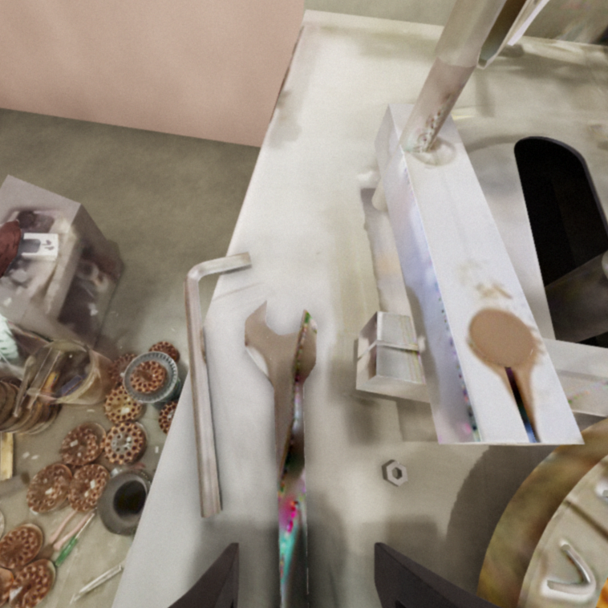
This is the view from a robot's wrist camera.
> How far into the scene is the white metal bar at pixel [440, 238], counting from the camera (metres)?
0.113 metres.
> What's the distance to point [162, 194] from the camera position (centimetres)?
130.8 centimetres.
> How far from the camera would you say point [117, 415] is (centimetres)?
74.2 centimetres.
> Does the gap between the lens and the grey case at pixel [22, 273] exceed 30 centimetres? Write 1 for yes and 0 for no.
1
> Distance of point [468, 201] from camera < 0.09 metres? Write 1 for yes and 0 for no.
0
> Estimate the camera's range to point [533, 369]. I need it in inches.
3.5 inches.
